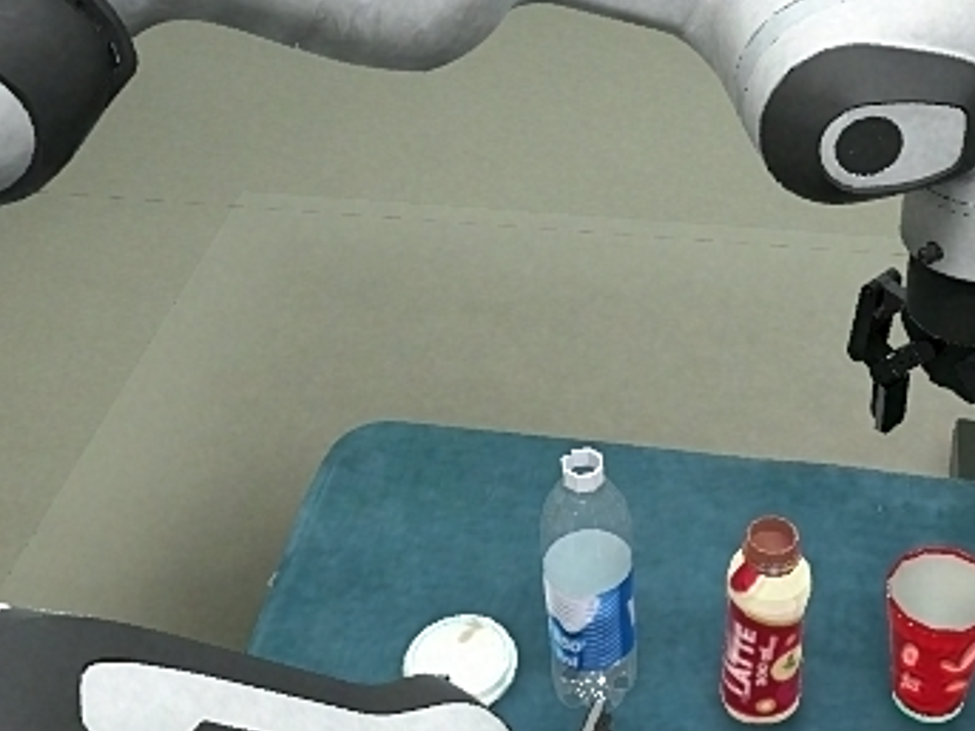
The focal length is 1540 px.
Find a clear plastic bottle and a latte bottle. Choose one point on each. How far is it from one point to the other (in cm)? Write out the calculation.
Clear plastic bottle: pixel (584, 578), depth ≈ 100.4 cm
Latte bottle: pixel (768, 561), depth ≈ 99.5 cm
Difference in the image plane ≈ 12.0 cm
Depth difference = 100.4 − 99.5 = 0.9 cm
Straight-line distance = √(difference in the image plane² + depth difference²) = √(12.0² + 0.9²) = 12.0 cm
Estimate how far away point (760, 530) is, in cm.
102.0
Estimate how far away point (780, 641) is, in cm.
102.9
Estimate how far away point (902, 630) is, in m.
1.033
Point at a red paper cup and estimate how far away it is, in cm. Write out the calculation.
Pixel: (953, 584)
Edge pixels: (943, 548), (943, 722)
Size in pixels = 722 − 548 = 174 px
Actual size ≈ 12.2 cm
Depth = focal length × actual size ÷ size in pixels = 1540 × 12.2 ÷ 174 = 108.0 cm
